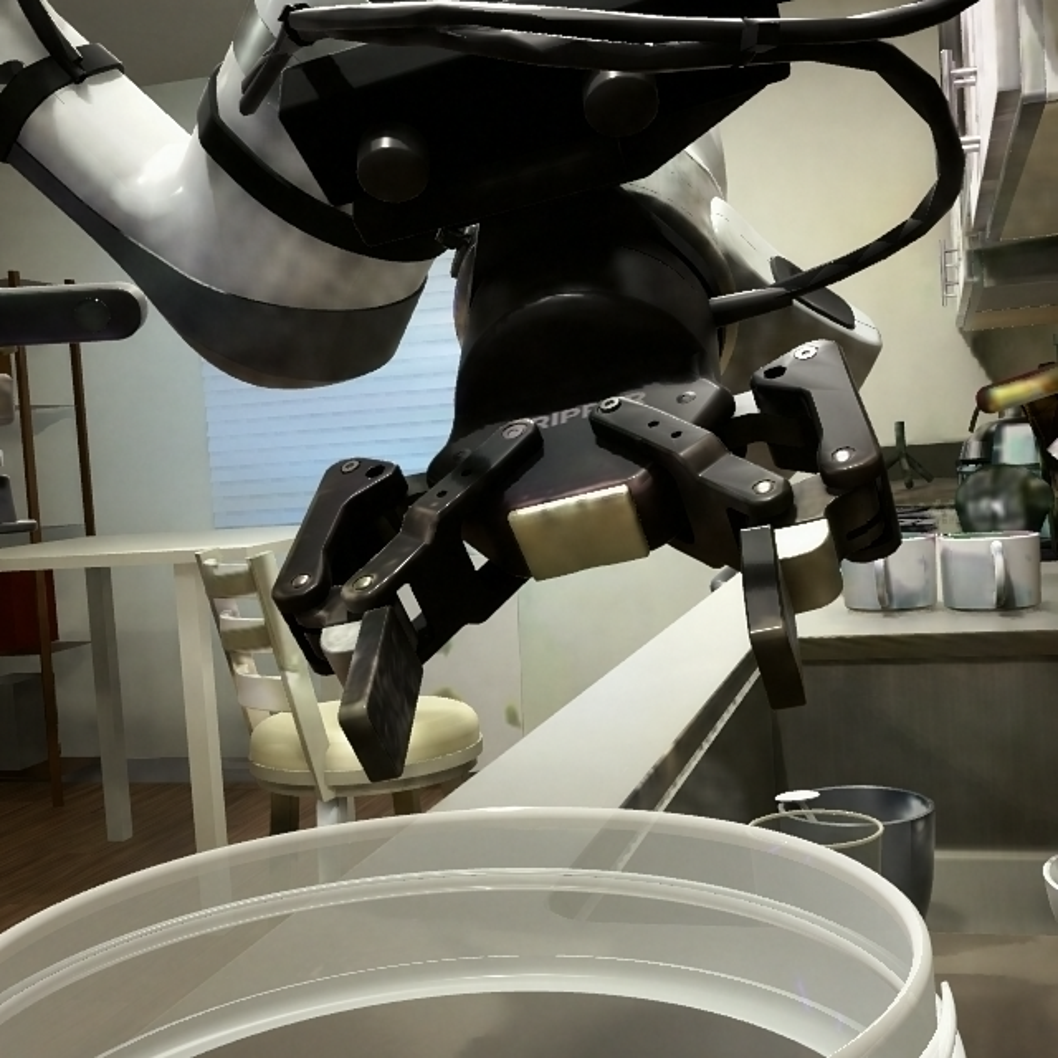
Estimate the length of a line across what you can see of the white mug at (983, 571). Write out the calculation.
True size ~ 8.6 cm
Edges: (941, 571), (1041, 571)
Size in the image = 1041 - 941 = 100 px
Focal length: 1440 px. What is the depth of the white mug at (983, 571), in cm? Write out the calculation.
Distance = focal length * true size / size in the image = 1440 * 8.6 / 100 = 123.8 cm
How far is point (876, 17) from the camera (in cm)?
28.7
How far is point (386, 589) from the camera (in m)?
0.339
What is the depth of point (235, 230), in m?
0.487
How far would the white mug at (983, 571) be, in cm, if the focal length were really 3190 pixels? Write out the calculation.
Distance = focal length * true size / size in the image = 3190 * 8.6 / 100 = 274.3 cm
